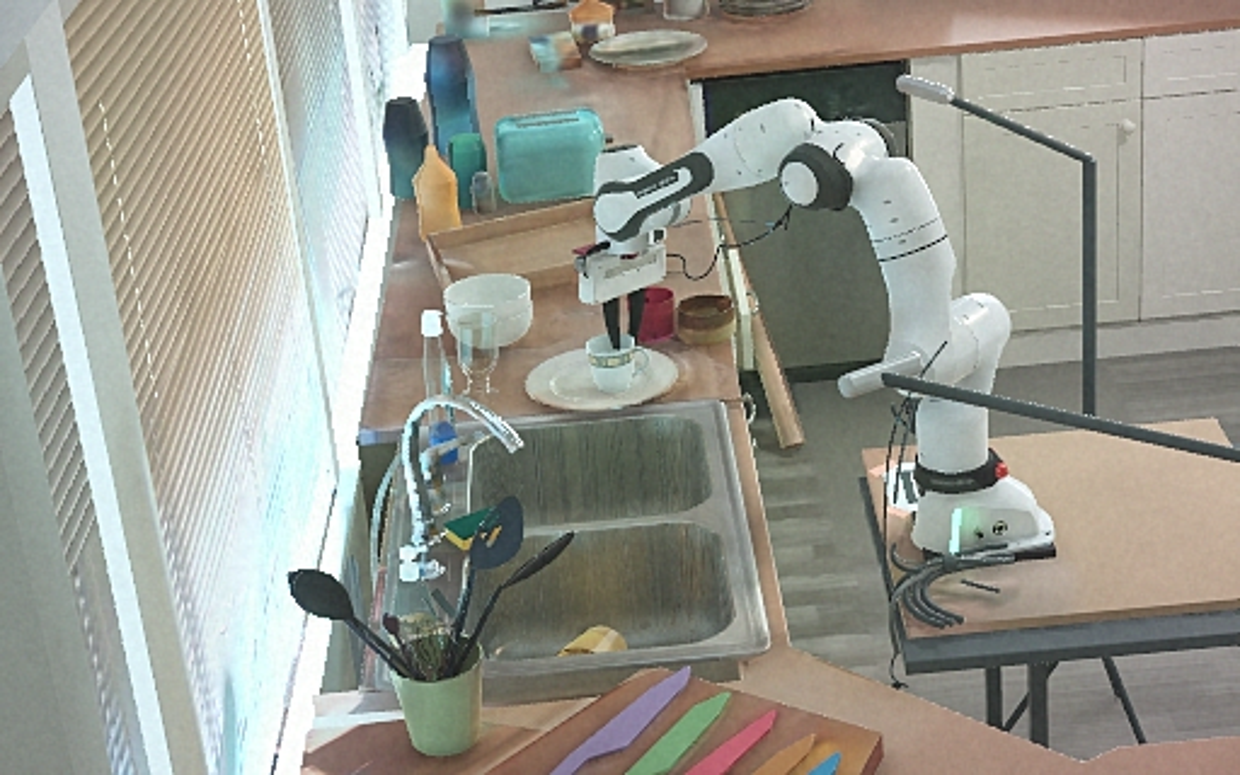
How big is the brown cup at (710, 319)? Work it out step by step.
Real size ≈ 10.6 cm
Edges: (676, 319), (735, 319)
Apparent size = 735 − 676 = 59 px
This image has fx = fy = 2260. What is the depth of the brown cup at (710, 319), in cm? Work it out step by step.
Depth = focal length × real size ÷ apparent size = 2260 × 10.6 ÷ 59 = 406.0 cm
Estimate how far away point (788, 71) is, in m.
5.696
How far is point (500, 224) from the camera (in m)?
4.630
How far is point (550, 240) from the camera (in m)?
4.595
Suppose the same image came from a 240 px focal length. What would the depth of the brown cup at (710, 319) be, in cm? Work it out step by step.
Depth = focal length × real size ÷ apparent size = 240 × 10.6 ÷ 59 = 43.1 cm
